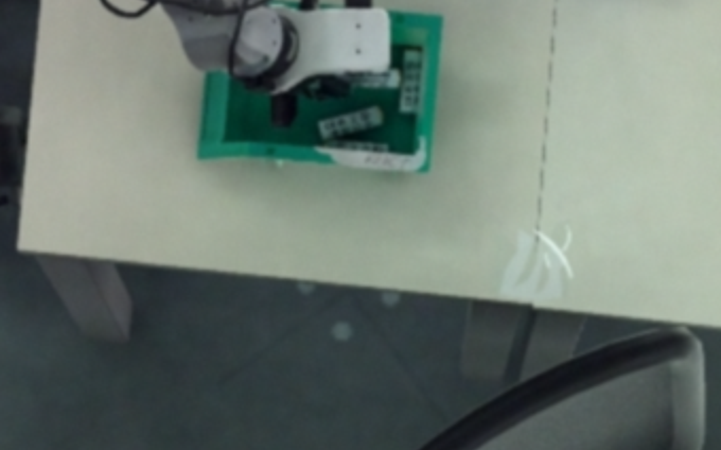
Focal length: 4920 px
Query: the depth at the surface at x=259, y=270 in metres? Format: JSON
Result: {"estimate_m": 3.84}
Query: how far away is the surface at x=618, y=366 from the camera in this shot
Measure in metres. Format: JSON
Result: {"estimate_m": 3.41}
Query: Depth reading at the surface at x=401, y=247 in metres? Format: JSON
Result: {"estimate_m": 3.84}
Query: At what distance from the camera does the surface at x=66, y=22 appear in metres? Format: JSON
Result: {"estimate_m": 3.86}
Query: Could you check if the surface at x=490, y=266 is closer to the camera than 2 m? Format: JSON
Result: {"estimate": false}
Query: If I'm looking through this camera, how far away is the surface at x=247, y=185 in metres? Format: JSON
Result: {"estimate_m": 3.85}
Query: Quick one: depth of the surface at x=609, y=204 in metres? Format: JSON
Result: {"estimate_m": 3.84}
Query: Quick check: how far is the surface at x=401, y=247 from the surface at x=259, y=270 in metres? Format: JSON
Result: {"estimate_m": 0.11}
